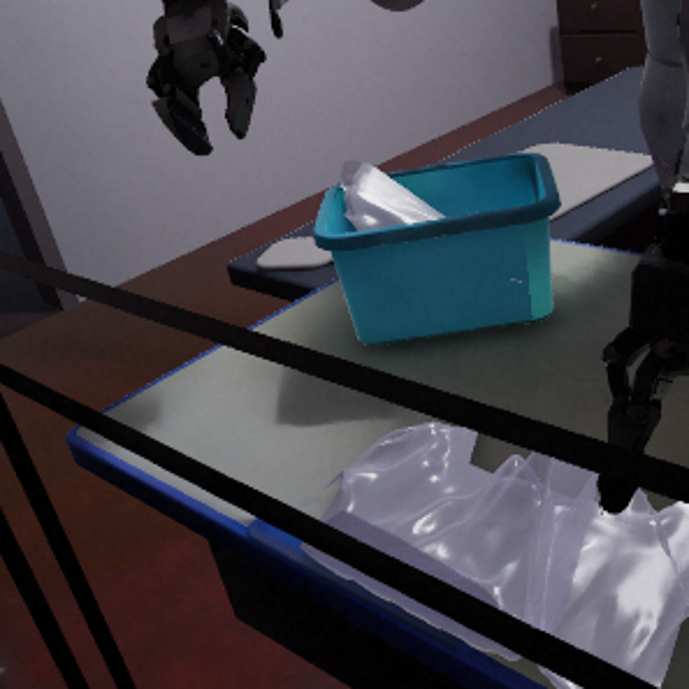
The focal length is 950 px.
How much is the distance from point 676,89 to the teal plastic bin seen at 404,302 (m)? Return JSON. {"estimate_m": 0.345}
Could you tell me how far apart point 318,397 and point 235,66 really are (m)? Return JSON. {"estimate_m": 0.285}
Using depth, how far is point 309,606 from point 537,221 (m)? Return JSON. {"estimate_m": 0.328}
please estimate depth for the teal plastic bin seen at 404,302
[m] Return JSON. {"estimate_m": 0.751}
